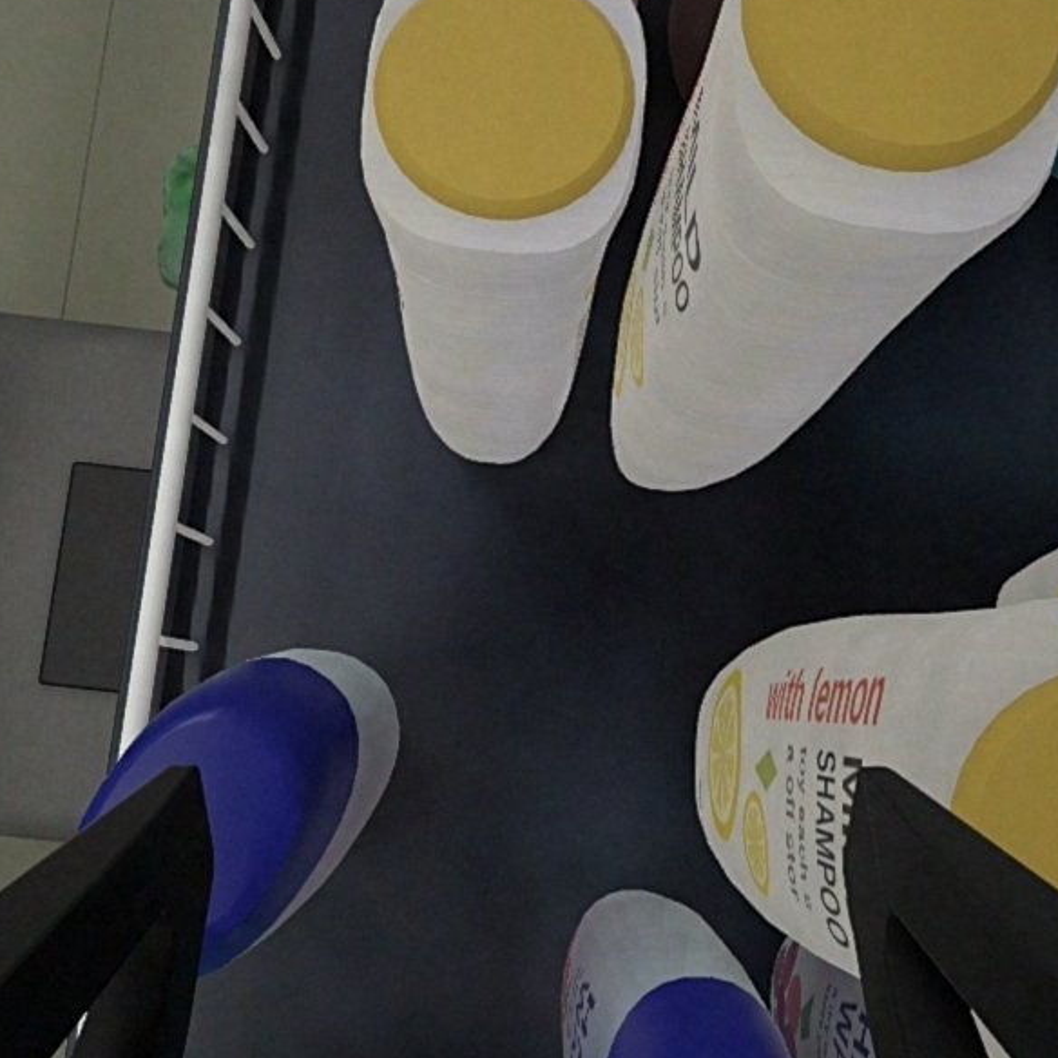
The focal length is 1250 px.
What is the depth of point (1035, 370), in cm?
37.9
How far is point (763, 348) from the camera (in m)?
0.206
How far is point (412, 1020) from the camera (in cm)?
35.1
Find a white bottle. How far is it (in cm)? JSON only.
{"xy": [484, 401], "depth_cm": 26.6}
